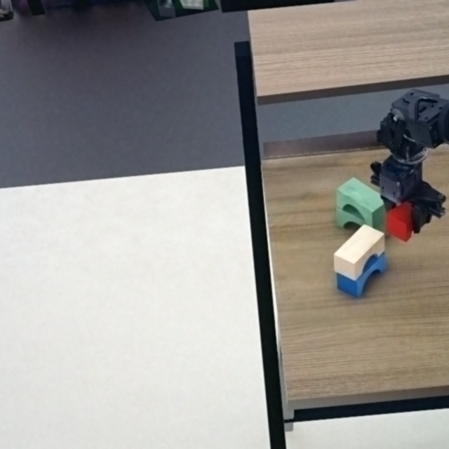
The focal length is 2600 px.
estimated depth of the natural wood arch block @ (x=367, y=240): 3.0 metres
